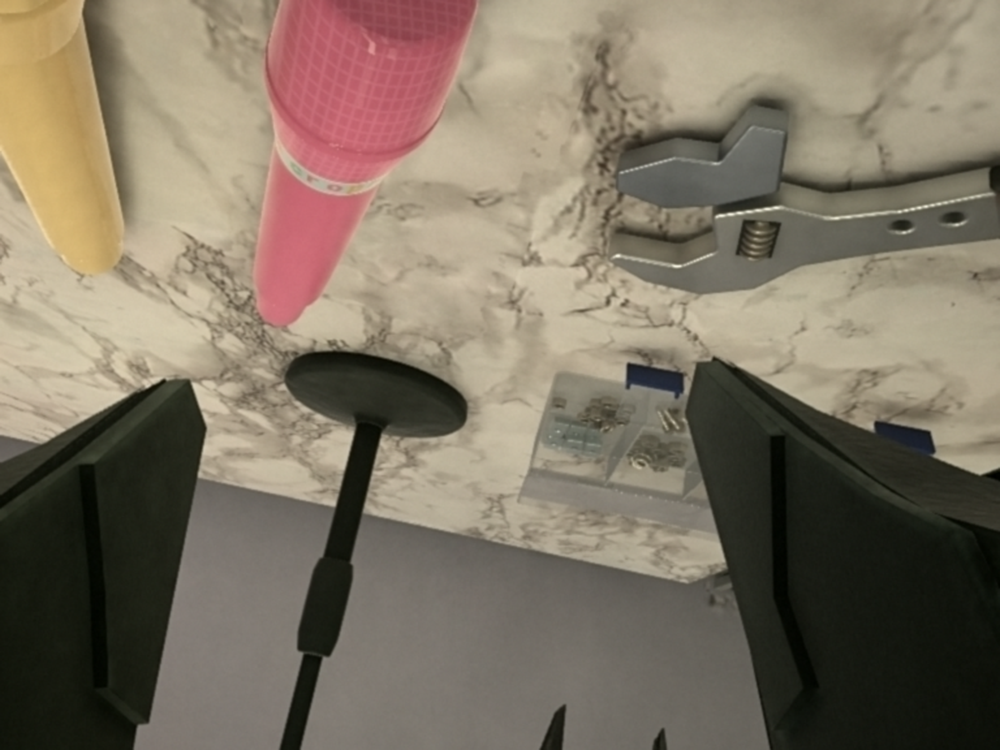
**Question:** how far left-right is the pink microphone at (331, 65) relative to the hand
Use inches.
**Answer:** I'd say 1 in to the left.

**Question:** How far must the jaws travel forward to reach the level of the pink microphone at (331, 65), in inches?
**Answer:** 3 in in the pointing direction.

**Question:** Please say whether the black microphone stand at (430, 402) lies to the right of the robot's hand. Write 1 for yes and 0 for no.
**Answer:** 0

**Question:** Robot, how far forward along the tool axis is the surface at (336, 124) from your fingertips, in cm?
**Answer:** Roughly 9 cm.

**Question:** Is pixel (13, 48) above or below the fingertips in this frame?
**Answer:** Pixel (13, 48) appears above the fingertips in the frame.

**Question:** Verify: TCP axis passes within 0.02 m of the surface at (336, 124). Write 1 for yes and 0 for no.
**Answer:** 0

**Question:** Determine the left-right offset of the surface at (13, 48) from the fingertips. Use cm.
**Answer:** Roughly 10 cm to the left.

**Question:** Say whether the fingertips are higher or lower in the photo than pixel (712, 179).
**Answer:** The fingertips are lower in the photo.

